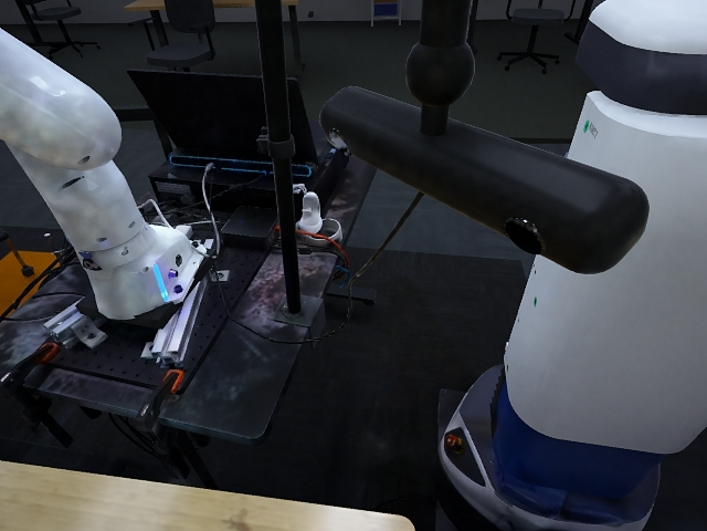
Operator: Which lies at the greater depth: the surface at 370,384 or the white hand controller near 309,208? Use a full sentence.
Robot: Comparing how far the surface at 370,384 and the white hand controller near 309,208 are from the camera, the farther is the surface at 370,384.
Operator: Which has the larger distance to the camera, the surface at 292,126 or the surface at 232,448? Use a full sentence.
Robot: Of the surface at 292,126 and the surface at 232,448, the one with the larger depth is the surface at 232,448.
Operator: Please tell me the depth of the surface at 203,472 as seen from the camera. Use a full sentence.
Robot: The surface at 203,472 appears at a camera distance of 103.7 cm.
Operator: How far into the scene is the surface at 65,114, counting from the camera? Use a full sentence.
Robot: From the viewpoint of this photo, the surface at 65,114 is 46.6 cm away.
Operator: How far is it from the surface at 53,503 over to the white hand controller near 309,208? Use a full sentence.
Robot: The actual distance between the surface at 53,503 and the white hand controller near 309,208 is close to 65.5 cm.
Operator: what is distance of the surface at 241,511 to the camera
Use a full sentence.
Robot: The surface at 241,511 appears at a camera distance of 49.4 cm.
